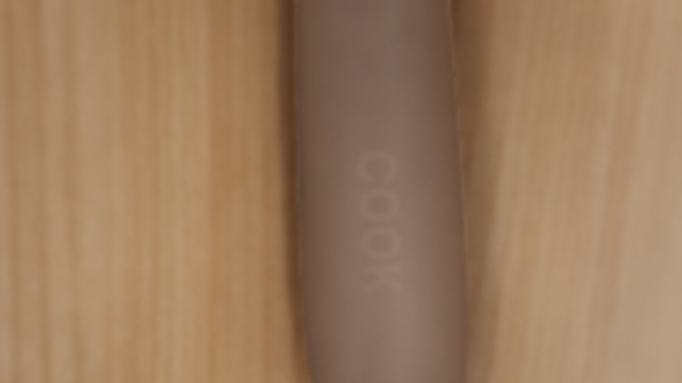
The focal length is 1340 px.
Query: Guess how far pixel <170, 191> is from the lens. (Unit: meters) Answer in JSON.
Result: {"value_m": 0.204}
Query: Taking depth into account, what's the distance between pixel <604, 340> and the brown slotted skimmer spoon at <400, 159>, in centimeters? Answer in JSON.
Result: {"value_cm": 5.1}
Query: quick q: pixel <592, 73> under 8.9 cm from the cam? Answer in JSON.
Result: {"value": false}
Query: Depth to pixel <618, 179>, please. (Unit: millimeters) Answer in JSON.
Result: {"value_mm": 202}
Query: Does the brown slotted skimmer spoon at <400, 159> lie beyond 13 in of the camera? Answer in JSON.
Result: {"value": false}
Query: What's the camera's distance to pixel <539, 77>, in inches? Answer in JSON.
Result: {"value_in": 7.8}
